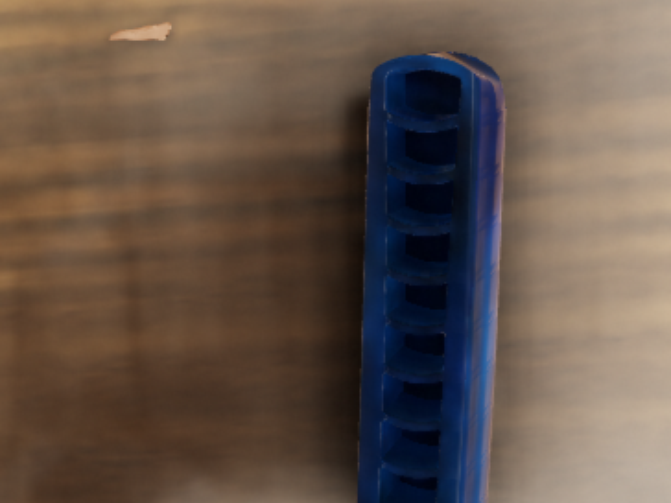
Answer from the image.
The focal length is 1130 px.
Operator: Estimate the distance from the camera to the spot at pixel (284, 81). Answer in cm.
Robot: Roughly 10.4 centimeters from the viewpoint.
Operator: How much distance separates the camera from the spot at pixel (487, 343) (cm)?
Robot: Roughly 9.9 centimeters.
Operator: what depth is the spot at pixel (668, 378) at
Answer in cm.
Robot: Approximately 10.7 centimeters.
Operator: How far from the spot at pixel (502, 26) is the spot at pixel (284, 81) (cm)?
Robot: My estimate is 2.1 centimeters.
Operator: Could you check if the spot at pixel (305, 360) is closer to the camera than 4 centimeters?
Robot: no
